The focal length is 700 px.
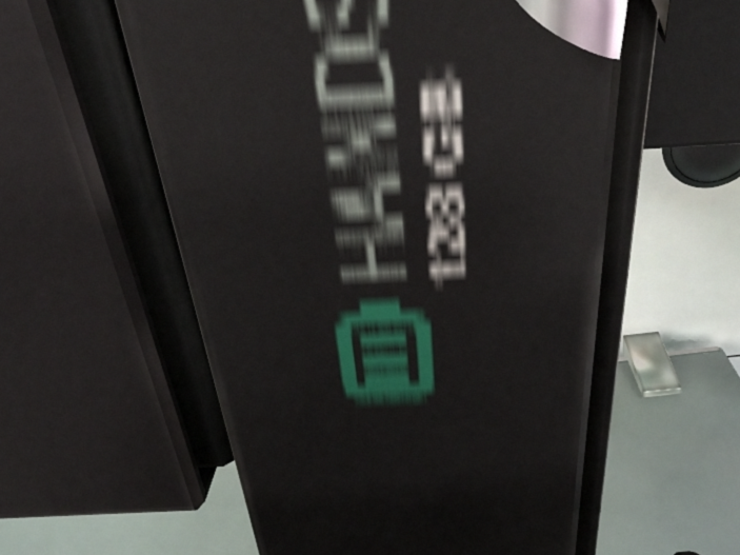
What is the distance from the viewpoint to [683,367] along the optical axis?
0.552 metres

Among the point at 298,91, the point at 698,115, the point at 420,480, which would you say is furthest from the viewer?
the point at 698,115

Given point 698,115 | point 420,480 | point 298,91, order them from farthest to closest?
point 698,115 → point 420,480 → point 298,91

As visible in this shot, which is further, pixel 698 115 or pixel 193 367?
pixel 698 115

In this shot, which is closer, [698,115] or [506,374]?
[506,374]

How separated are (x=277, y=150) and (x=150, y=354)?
0.082ft

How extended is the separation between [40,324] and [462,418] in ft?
0.133

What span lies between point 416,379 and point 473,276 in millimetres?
13

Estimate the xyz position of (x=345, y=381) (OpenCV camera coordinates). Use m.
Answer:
(-0.002, 0.010, 0.067)

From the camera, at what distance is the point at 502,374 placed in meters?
0.066

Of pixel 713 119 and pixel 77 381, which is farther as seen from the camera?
pixel 713 119

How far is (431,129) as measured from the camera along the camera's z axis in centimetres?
5.4

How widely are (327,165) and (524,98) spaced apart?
0.016 meters

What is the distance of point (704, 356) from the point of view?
557mm

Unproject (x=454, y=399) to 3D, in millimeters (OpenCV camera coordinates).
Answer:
(8, 12, 68)

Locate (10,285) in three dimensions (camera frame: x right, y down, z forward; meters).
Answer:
(-0.032, 0.001, 0.064)

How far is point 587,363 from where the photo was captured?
0.213 feet

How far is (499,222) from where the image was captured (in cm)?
5.8

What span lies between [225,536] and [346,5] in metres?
0.497

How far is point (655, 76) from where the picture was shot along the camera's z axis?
0.154 meters

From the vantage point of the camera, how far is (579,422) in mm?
68

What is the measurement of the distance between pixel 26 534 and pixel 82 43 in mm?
568

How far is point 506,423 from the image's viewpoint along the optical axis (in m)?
0.069
